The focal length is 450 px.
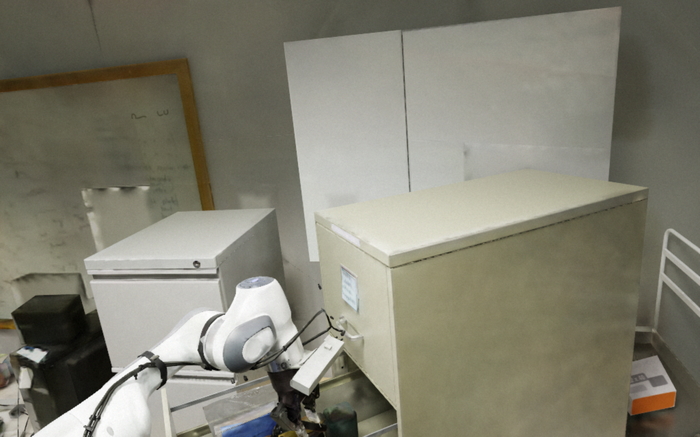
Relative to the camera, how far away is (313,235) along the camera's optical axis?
163.3 cm

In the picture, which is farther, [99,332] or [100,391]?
[99,332]

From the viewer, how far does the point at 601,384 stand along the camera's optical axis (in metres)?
1.172

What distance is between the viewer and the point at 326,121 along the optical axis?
4.931 ft

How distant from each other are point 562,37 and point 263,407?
130.8 centimetres

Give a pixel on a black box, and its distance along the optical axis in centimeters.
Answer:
(41, 310), 170.8 centimeters

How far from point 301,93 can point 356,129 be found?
8.56 inches

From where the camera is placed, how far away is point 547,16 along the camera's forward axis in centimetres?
129.5

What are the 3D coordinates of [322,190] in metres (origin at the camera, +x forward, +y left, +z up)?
(1.577, 0.096, 0.096)

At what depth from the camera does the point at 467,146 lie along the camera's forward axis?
1.441 m

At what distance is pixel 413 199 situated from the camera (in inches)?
45.92

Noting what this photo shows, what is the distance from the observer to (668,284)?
5.432 feet

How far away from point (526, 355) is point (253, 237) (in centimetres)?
82.6

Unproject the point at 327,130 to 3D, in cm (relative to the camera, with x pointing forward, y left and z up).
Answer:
(151.1, 7.6, 29.5)

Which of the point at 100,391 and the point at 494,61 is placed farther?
the point at 494,61

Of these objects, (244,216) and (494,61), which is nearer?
(494,61)

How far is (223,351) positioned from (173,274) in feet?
1.714

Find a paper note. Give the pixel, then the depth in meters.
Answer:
[348, 286], 1.007 meters

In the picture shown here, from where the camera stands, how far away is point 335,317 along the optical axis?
114.6 centimetres
